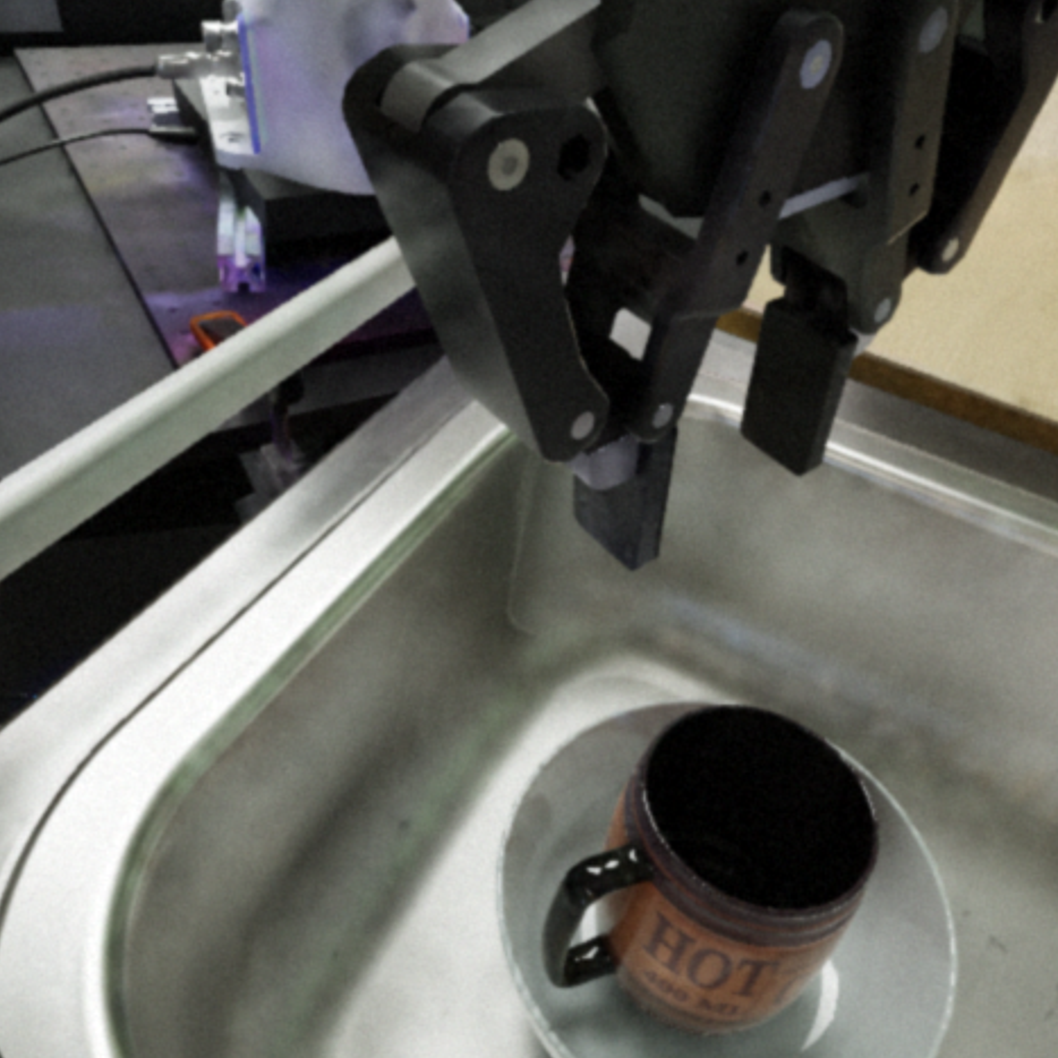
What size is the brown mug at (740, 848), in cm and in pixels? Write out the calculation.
Actual span ≈ 12.6 cm
Opposite edges: (638, 1008), (815, 733)
Span in pixels = √((815 − 638)² + (1008 − 733)²) = 327 px
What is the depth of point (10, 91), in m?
0.743
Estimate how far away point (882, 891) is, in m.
0.389
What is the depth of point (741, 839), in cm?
40.9
